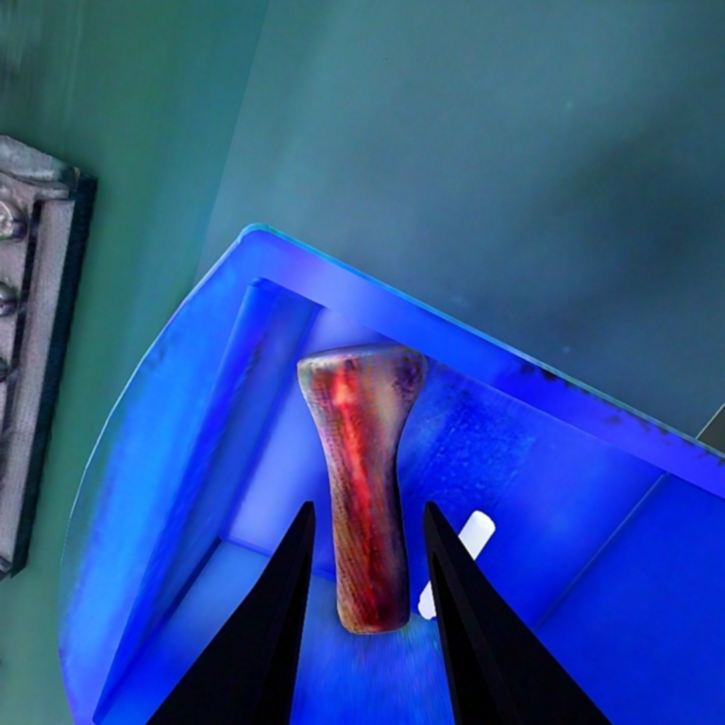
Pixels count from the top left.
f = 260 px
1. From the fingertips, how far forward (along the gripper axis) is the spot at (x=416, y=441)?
~1.0 inches
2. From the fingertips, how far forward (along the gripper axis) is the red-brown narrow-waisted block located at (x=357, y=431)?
~0.5 inches
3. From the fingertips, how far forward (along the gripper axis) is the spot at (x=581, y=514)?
~0.6 inches
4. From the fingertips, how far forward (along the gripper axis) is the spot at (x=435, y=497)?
~0.7 inches
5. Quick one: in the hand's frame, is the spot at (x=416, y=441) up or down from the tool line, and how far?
Up by 0.4 inches
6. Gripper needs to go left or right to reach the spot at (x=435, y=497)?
Right
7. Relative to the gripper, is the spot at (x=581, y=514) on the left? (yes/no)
No
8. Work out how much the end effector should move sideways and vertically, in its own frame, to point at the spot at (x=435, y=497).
Right by 1.3 inches, down by 0.8 inches
